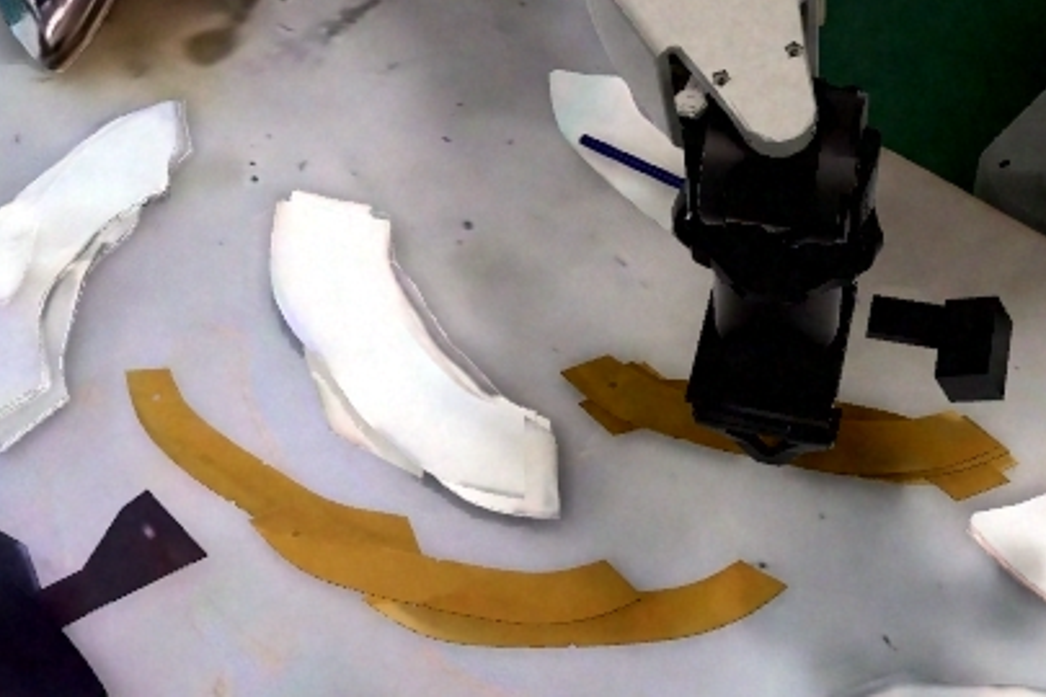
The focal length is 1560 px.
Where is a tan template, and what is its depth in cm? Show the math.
Location: (321, 545)
Opposite edges: (261, 535), (627, 606)
Span in pixels = √((627 - 261)² + (606 - 535)²) = 373 px
Real span ≈ 20.6 cm
Depth = focal length · real span / span in pixels = 1560 · 20.6 / 373 = 86.2 cm
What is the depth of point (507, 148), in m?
1.007
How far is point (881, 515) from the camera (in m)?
0.822
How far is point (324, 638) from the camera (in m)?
0.833
